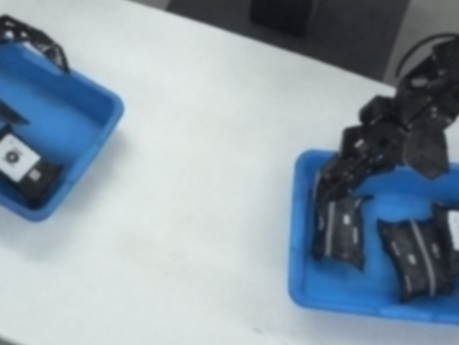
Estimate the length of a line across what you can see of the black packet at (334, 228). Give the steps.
Real size ≈ 7.4 cm
Endpoints: (313, 226), (363, 233)
Apparent size = sqrt((363 - 313)^2 + (233 - 226)^2) = 50 px
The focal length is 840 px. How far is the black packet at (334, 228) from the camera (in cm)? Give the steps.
Distance = focal length * real size / apparent size = 840 * 7.4 / 50 = 124.3 cm
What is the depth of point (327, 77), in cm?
139.5
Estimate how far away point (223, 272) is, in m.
1.252
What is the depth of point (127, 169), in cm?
132.6
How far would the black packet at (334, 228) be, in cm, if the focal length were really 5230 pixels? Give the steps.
Distance = focal length * real size / apparent size = 5230 * 7.4 / 50 = 774.0 cm
